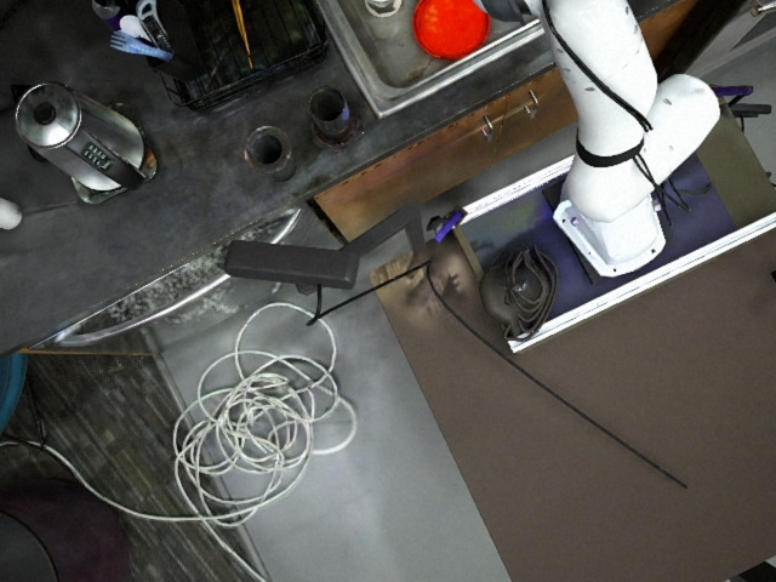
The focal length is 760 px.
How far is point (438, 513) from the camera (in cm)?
220.4
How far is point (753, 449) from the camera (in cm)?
144.8
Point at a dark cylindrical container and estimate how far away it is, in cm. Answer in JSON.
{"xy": [321, 100], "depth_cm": 135.7}
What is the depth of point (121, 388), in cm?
230.0
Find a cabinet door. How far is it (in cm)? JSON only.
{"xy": [456, 163], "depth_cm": 190.1}
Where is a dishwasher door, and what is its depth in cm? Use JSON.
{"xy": [169, 298], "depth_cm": 163.4}
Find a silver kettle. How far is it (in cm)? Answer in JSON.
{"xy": [75, 137], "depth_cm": 122.4}
